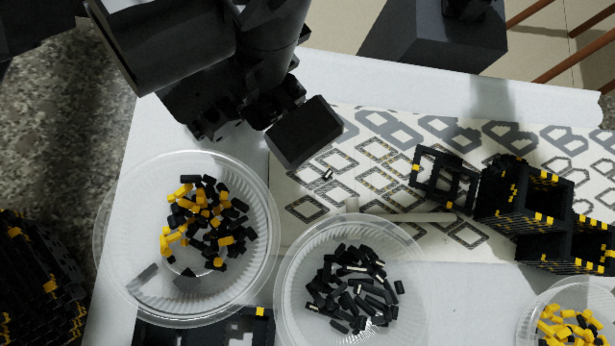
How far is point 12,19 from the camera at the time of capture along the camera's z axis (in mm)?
115

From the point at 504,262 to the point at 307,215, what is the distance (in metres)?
0.25

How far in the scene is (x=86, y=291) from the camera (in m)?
0.39

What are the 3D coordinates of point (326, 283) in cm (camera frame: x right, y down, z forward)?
(2.1, 12.1, 42.7)

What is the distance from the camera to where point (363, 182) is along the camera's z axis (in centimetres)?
46.9

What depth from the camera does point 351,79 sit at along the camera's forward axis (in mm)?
500

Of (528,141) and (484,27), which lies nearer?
(528,141)

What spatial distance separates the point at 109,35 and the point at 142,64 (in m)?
0.03

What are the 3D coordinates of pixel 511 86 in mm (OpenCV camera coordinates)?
(285, -120, 542)

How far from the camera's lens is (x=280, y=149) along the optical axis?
315mm

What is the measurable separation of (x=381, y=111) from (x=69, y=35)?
0.38 meters

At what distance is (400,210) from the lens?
1.541 feet

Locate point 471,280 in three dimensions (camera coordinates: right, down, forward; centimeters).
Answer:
(19.7, 12.9, 46.8)

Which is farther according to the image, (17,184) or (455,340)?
(455,340)

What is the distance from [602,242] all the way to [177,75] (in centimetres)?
47.7

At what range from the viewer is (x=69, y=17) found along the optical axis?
0.499 feet

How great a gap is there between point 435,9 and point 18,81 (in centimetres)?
53.1

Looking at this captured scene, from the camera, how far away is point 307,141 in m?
0.31

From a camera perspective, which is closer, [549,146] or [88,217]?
[88,217]

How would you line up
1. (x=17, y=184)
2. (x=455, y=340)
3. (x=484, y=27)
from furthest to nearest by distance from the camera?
(x=484, y=27)
(x=455, y=340)
(x=17, y=184)

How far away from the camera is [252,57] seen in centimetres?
27.0

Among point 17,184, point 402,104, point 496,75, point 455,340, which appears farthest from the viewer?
point 496,75

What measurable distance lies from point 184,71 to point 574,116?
1.828 feet
